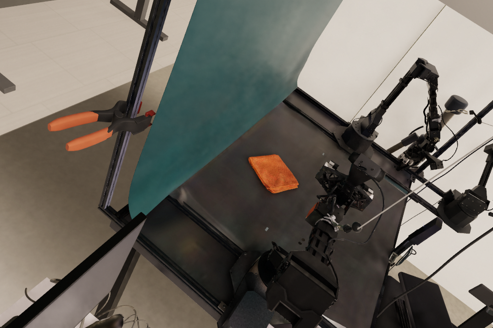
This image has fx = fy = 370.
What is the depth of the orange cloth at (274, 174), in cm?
137.4
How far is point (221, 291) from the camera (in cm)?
96.6
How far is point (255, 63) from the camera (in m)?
1.10
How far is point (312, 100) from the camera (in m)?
1.84
